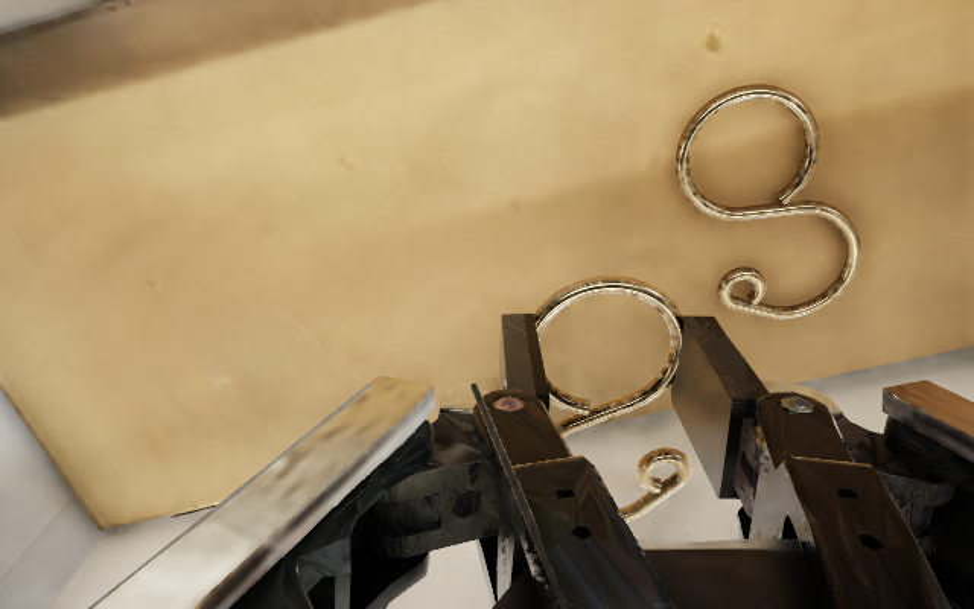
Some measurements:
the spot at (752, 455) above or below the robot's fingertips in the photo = Below.
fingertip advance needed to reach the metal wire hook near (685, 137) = 4.0 centimeters.
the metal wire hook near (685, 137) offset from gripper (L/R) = Right by 2.5 centimeters.
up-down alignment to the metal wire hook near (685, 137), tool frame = Up by 4.0 centimeters.
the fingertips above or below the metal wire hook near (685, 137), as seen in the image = Below.
